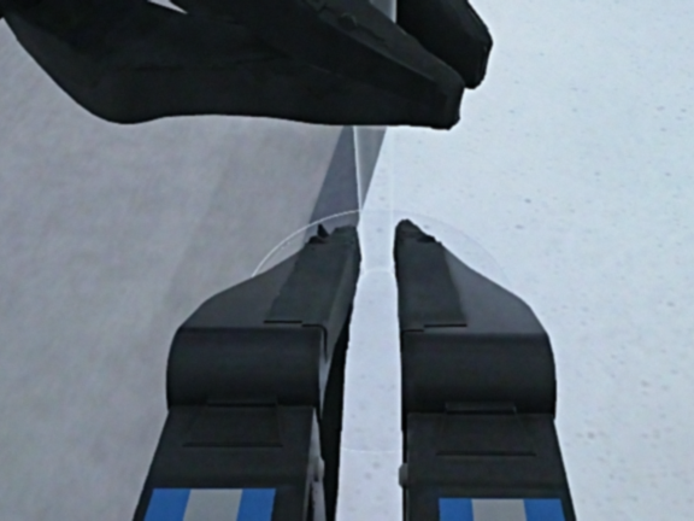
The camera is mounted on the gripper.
Which is further off, point x=175, y=80 or point x=224, y=458? Tell me briefly. Answer: Farther: point x=175, y=80
Which is further off, point x=329, y=162 or point x=264, y=66? Tell me briefly. Answer: Farther: point x=329, y=162
Which is further off, point x=506, y=415 or point x=269, y=133? Tell me briefly. Answer: Farther: point x=269, y=133
the depth at point x=84, y=376? Tell me briefly. Answer: Point x=84, y=376 sits about 135.6 cm away.
How far is point x=84, y=376 located from point x=269, y=133? Tell me briefly. Answer: Roughly 71.1 cm.
